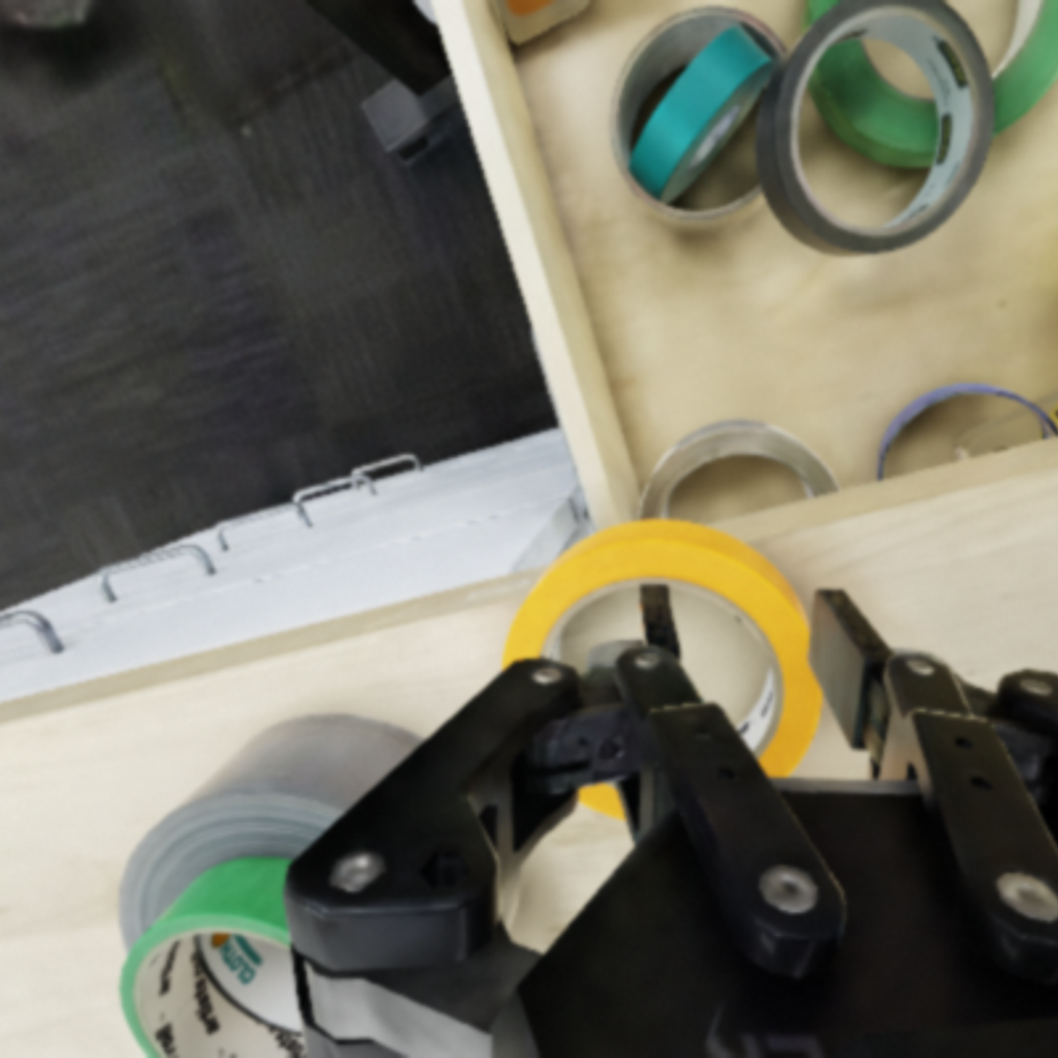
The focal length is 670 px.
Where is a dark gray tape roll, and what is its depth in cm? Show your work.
Location: (948, 43)
Opposite edges: (756, 128), (993, 128)
Size in pixels = 993 - 756 = 237 px
Physical size ~ 9.8 cm
Depth = focal length * physical size / size in pixels = 670 * 9.8 / 237 = 27.7 cm
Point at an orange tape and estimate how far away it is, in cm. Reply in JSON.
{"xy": [596, 567], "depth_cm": 21.1}
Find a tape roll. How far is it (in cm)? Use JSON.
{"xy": [749, 440], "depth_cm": 32.5}
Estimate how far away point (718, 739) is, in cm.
9.4
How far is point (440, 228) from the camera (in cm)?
105.1
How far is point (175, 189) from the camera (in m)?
1.079
